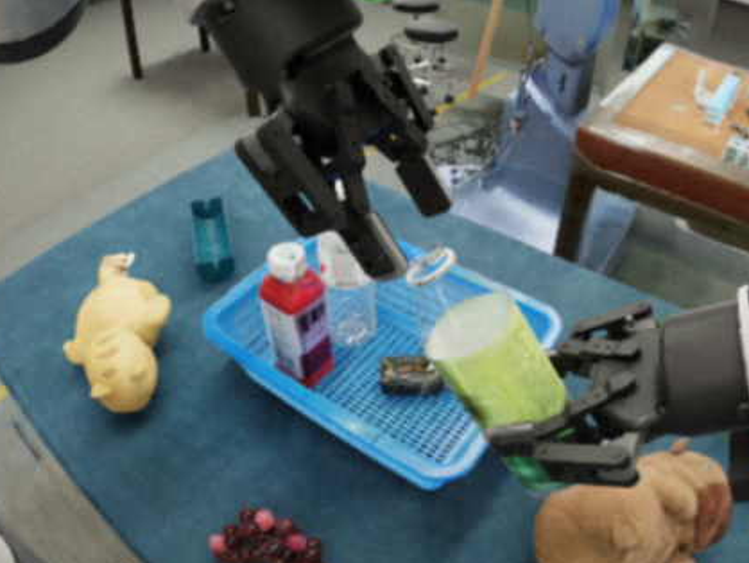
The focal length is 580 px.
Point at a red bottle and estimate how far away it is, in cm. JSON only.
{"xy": [284, 305], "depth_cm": 57.1}
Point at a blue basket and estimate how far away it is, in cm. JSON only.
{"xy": [314, 404], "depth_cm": 52.3}
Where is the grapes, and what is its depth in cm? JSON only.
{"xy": [258, 524], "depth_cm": 45.4}
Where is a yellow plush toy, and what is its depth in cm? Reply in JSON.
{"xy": [122, 382], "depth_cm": 55.7}
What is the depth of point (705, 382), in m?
0.27
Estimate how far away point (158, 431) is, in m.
0.59
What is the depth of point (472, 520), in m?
0.53
